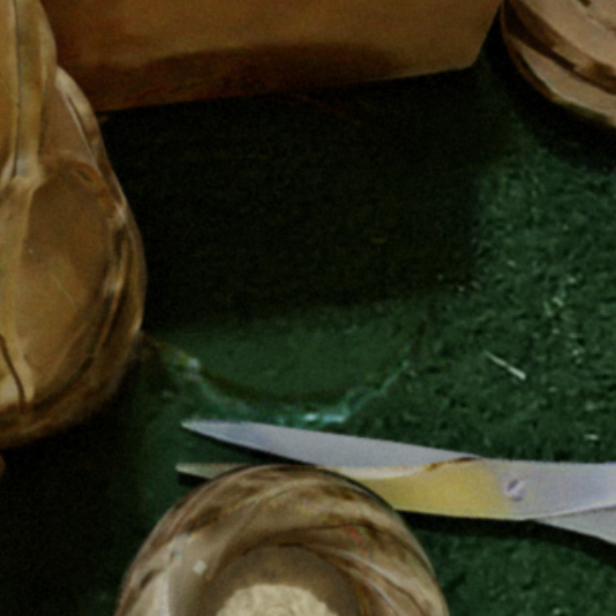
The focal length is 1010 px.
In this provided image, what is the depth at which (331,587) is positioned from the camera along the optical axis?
20.9 centimetres

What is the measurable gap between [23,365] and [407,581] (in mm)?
80

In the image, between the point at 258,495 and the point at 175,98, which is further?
the point at 175,98

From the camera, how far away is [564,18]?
0.229 metres

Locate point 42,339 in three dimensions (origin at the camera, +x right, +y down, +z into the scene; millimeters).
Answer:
(-47, 6, 175)

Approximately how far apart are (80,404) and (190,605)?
50 millimetres

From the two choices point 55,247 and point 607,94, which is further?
point 607,94

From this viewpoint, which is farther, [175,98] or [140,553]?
[175,98]

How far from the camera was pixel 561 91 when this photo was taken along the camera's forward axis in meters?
0.235

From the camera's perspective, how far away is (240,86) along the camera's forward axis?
24.1 centimetres

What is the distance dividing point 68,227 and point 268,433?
3.16 inches

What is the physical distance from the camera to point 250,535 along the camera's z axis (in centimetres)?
19.5

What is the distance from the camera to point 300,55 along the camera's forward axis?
0.230 meters

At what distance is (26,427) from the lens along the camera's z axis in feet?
0.677

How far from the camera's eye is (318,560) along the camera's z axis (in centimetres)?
21.0

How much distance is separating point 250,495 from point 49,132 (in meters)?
0.085

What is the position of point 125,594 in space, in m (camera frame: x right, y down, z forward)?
(-0.036, 0.056, 0.196)

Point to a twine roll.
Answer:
(331, 610)
